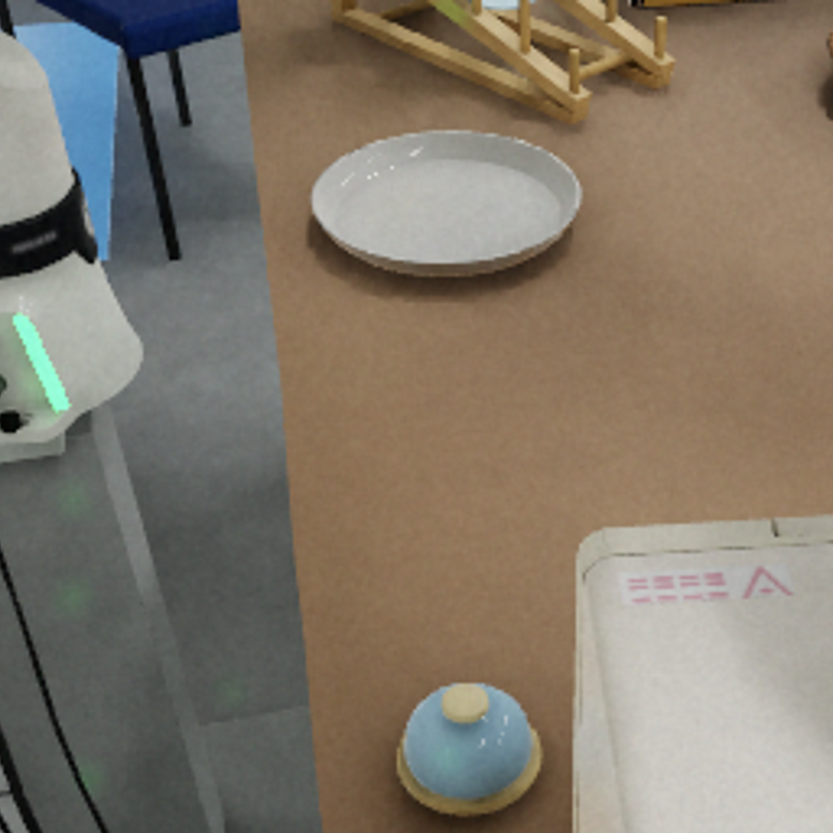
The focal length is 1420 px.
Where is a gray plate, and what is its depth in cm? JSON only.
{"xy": [411, 187], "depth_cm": 102.1}
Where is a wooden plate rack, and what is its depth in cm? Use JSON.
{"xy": [489, 27], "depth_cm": 112.3}
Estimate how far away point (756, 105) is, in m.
1.143
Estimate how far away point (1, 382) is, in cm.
95.9
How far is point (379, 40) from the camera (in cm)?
122.6
